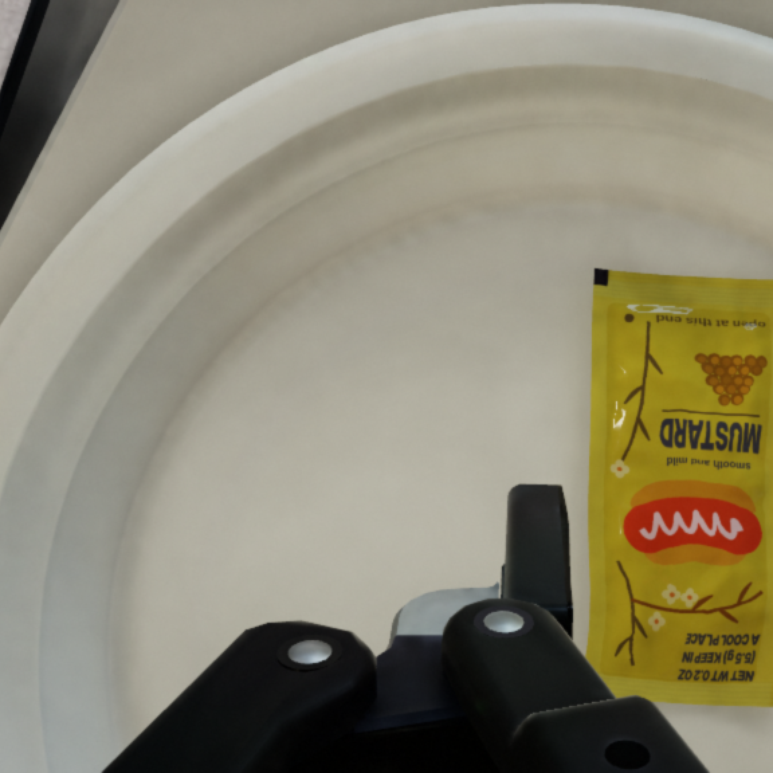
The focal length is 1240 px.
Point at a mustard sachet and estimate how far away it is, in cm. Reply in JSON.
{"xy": [690, 360], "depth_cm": 23.4}
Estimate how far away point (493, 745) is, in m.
0.107
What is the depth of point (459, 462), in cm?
23.3
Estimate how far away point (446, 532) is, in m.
0.231
